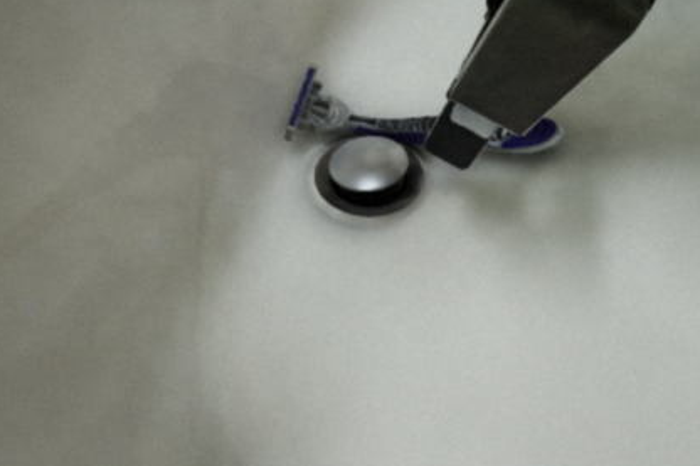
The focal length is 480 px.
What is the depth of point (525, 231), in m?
0.189
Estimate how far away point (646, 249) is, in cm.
17.1
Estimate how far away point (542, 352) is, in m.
0.156
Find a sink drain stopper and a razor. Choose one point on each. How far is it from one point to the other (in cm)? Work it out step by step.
Sink drain stopper: at (364, 165), depth ≈ 21.5 cm
Razor: at (397, 130), depth ≈ 23.0 cm
Offset across the image ≈ 2.5 cm
Depth offset = 23.0 - 21.5 = 1.5 cm
Straight-line distance = √(offset across the image² + depth offset²) = √(2.5² + 1.5²) = 2.9 cm
